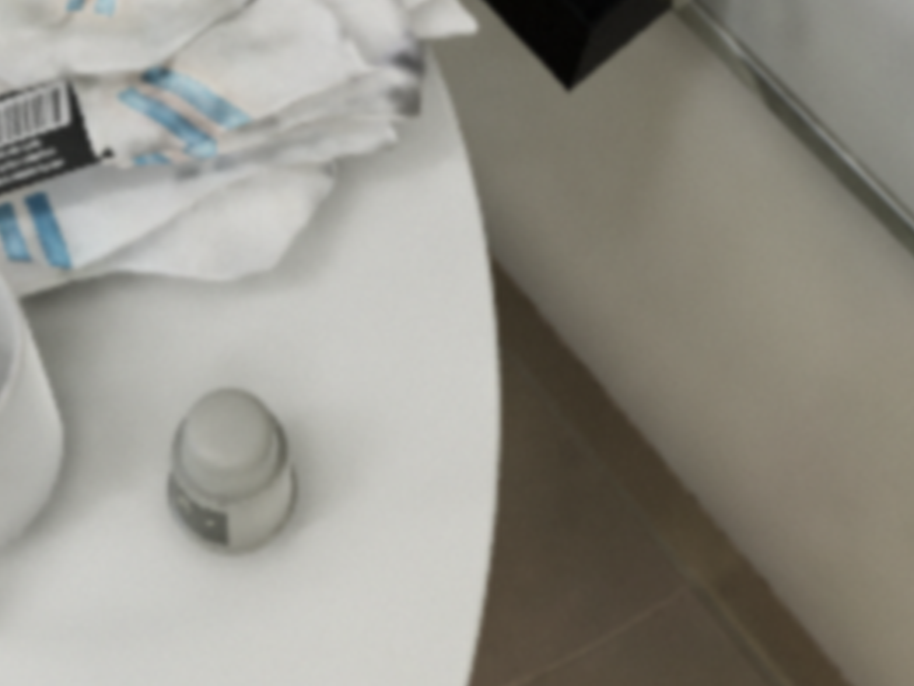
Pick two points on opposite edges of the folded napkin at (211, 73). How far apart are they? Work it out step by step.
Physical size ~ 10.0 cm
Endpoints: (84, 125), (338, 22)
Apparent size = sqrt((338 - 84)**2 + (125 - 22)**2) = 274 px
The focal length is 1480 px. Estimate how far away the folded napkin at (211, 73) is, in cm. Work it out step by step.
Distance from the camera = focal length * physical size / apparent size = 1480 * 10.0 / 274 = 54.0 cm
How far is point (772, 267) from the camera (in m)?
0.931
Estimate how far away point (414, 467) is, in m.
0.530
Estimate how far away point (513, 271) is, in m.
1.278
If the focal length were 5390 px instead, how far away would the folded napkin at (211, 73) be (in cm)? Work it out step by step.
Distance from the camera = focal length * physical size / apparent size = 5390 * 10.0 / 274 = 196.7 cm
